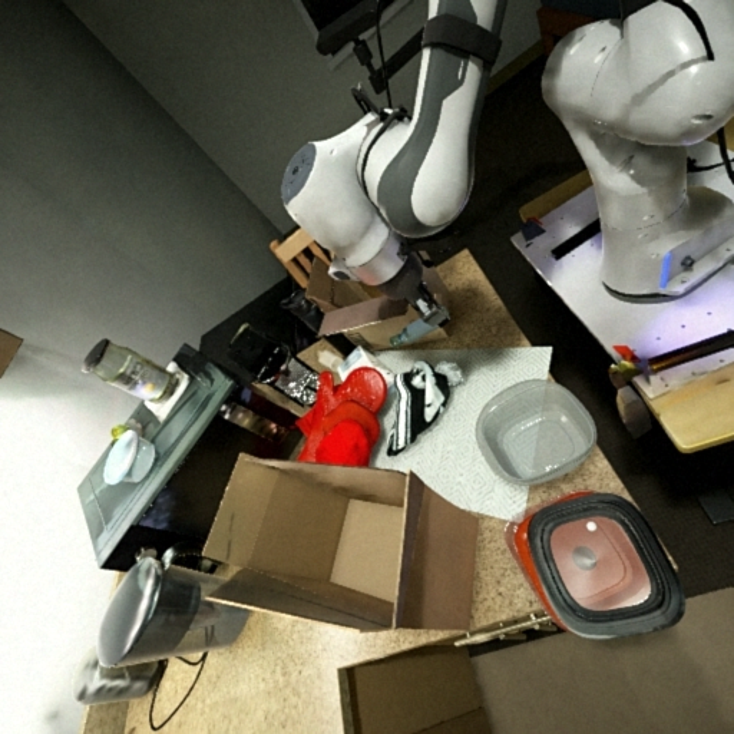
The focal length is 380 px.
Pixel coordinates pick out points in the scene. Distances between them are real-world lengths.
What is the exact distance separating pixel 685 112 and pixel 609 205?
0.623 feet

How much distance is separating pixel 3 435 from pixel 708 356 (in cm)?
156.0

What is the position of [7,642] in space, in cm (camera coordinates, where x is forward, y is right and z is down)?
(83.5, -78.2, 60.1)

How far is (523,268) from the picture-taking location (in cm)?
204.9

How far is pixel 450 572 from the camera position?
0.593m

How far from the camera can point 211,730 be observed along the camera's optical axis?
0.796m

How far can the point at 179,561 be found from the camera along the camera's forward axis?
883 mm

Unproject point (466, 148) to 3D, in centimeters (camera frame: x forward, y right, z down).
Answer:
(36.8, 9.6, -21.0)

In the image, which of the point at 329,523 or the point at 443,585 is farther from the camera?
the point at 329,523

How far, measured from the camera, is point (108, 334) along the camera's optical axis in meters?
1.443

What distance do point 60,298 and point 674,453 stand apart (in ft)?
6.996

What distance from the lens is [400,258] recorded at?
51.8 centimetres

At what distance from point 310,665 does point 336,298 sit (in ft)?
2.683

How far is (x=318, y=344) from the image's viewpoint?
124.8cm

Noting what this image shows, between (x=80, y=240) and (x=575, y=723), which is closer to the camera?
(x=575, y=723)

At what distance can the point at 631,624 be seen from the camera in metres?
0.492

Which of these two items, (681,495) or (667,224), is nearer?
(667,224)
